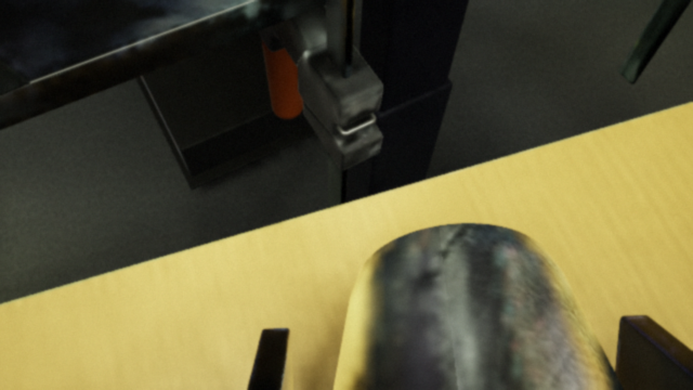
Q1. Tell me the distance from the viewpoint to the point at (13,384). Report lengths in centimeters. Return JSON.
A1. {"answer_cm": 18.4}

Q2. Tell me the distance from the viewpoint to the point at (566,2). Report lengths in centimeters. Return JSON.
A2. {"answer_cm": 130.4}

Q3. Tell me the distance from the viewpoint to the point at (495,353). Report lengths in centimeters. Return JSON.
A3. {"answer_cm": 11.9}

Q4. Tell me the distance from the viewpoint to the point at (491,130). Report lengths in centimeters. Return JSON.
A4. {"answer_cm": 113.1}

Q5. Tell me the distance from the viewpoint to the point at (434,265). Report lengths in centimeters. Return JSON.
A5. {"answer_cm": 14.0}

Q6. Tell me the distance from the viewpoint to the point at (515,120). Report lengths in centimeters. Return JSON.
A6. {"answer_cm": 114.4}

